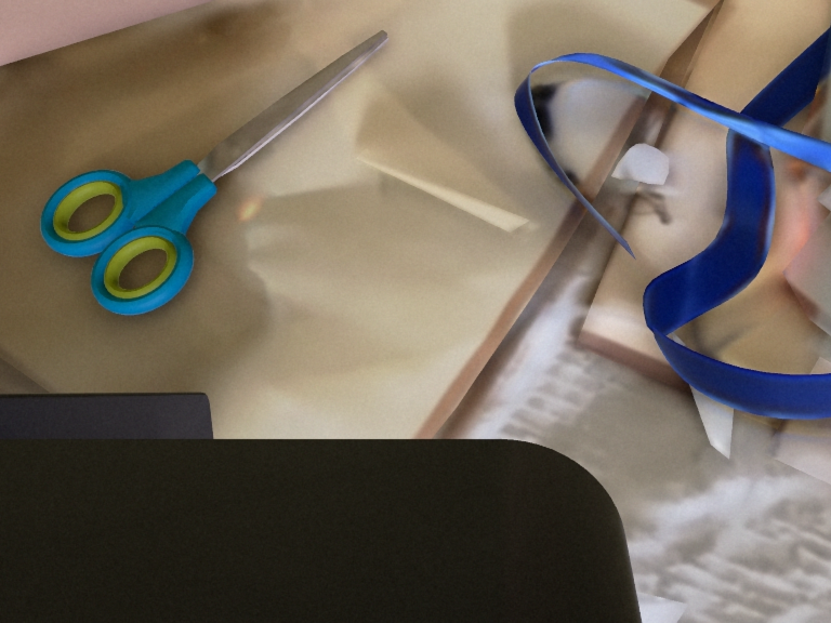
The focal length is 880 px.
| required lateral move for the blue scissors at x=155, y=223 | Left |
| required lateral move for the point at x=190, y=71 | Left |
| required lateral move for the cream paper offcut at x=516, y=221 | Left |
